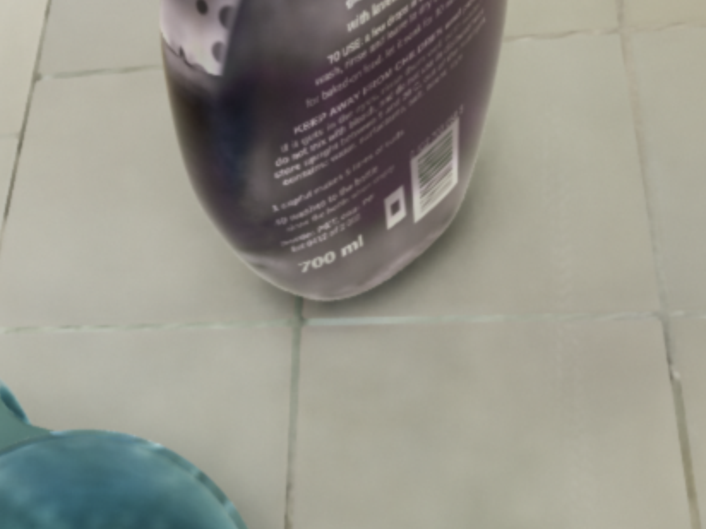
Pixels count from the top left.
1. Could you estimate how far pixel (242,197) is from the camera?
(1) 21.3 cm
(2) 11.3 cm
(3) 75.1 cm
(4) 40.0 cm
1
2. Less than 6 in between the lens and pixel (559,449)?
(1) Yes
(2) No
2
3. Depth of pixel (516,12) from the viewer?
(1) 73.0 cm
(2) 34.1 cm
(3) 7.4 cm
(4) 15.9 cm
2
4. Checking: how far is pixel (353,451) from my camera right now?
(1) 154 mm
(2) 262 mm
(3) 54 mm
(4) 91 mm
2
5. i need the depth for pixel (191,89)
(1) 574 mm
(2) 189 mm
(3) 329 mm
2
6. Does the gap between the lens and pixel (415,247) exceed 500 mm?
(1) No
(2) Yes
1
